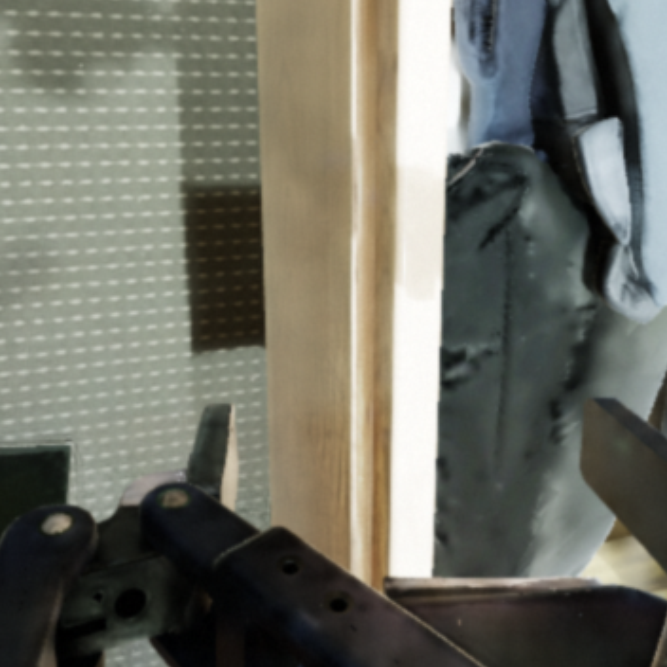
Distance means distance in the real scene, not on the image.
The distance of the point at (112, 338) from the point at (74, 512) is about 88.5 cm.
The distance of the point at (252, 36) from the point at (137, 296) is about 42.9 cm.
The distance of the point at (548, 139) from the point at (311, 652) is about 34.7 cm.
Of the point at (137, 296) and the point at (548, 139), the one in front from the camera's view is the point at (548, 139).
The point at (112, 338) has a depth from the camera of 93.8 cm.
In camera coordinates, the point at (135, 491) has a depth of 12.2 cm.
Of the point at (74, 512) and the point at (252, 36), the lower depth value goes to the point at (74, 512).
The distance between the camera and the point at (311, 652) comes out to 7.9 cm.
